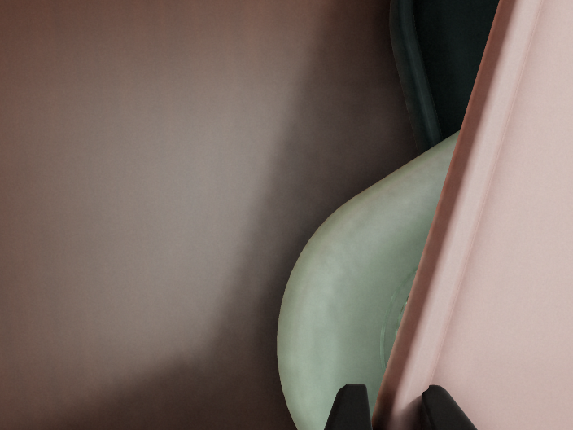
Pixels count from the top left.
**Now determine: the spot at pixel 570,199 or the spot at pixel 331,372, which is farther from the camera? Reply in plain English.**
Of the two, the spot at pixel 570,199 and the spot at pixel 331,372, the farther is the spot at pixel 331,372.

**Compute the depth of the spot at pixel 552,81 in camera coordinates. Reply in plain English.**
As far as I can tell, the spot at pixel 552,81 is 104 mm from the camera.

**Next, the distance between the spot at pixel 24,428 and the spot at pixel 89,219. Reply in plain English.**
Measured in 3D, the distance from the spot at pixel 24,428 to the spot at pixel 89,219 is 42 mm.

